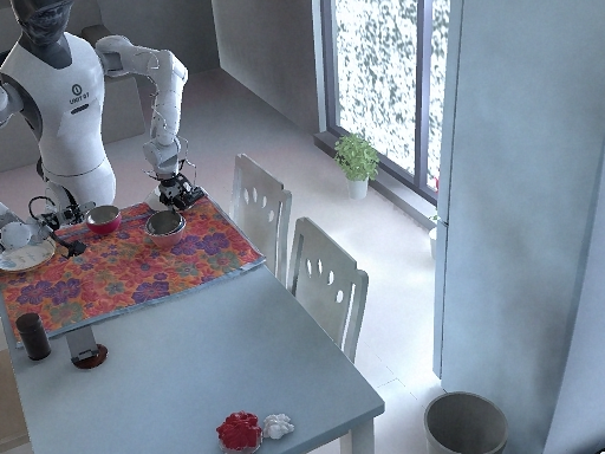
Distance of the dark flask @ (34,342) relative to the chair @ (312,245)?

About 2.8 ft.

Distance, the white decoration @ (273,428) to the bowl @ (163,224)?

About 3.2 ft.

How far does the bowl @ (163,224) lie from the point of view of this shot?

About 7.9 ft.

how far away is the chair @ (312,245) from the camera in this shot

About 7.1 ft.

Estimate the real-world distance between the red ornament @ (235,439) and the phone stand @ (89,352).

About 1.7 ft.

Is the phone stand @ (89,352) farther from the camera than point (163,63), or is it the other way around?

Point (163,63).

